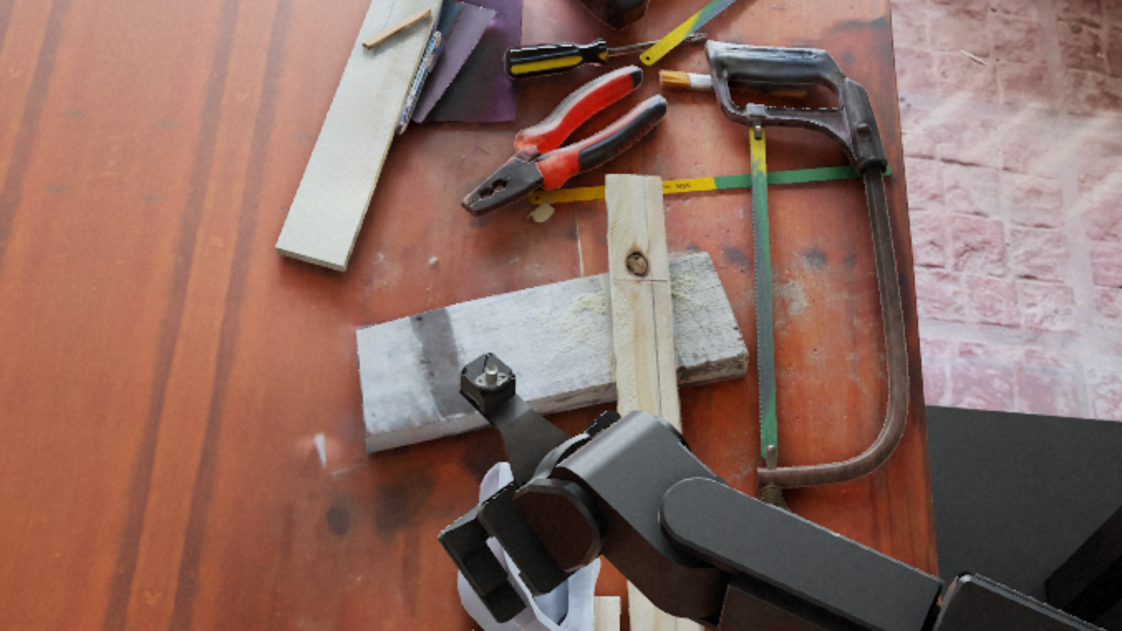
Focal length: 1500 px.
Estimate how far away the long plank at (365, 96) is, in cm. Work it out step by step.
Physical size ≈ 5.8 cm
Edge pixels: (338, 87), (402, 110)
Size in pixels = √((402 − 338)² + (110 − 87)²) = 68 px
Depth = focal length × physical size / size in pixels = 1500 × 5.8 / 68 = 127.9 cm
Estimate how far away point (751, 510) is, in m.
0.786
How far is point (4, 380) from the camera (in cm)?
109.6
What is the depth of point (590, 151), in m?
1.237
